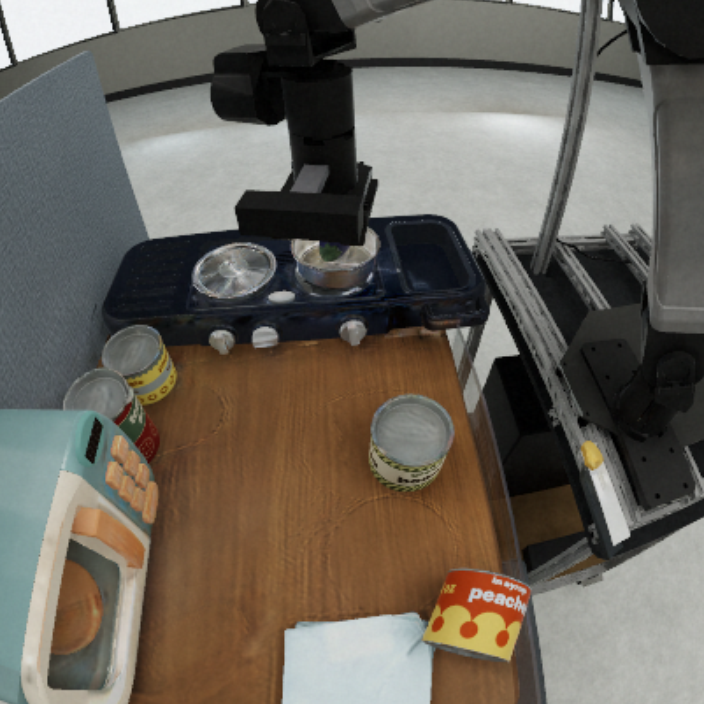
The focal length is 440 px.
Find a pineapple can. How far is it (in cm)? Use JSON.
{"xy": [162, 374], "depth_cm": 42.9}
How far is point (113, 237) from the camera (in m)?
0.578
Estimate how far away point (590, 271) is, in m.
0.577
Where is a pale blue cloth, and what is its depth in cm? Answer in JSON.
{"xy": [359, 673], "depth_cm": 23.0}
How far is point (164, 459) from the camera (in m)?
0.390
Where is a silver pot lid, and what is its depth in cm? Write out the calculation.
Pixel: (243, 265)
Endpoints: (193, 284), (275, 256)
Span in pixels = √((275 - 193)² + (284 - 256)²) = 87 px
Physical span ≈ 10.1 cm
Depth = focal length × physical span / span in pixels = 440 × 10.1 / 87 = 51.1 cm
